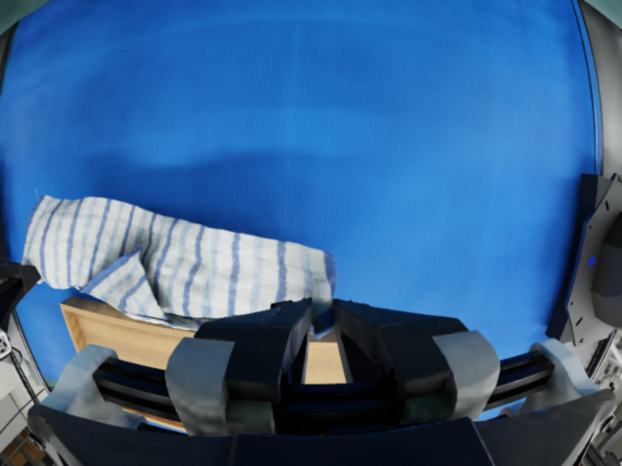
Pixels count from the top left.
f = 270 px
* **remaining end effector advance to the wooden tray wall at pixel 66,315:** 8.2 centimetres.
* **sideways and up-down gripper shift to the wooden tray wall at pixel 66,315:** Left 31.4 centimetres, down 8.5 centimetres.
